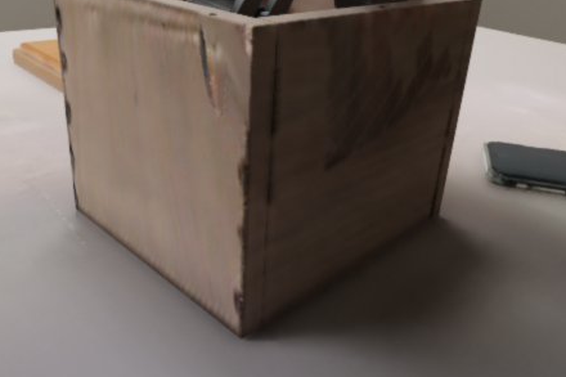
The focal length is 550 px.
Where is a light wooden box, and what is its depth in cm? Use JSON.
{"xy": [297, 104], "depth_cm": 21.1}
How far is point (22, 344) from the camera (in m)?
0.23
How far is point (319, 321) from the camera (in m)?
0.25
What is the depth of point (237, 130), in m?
0.20
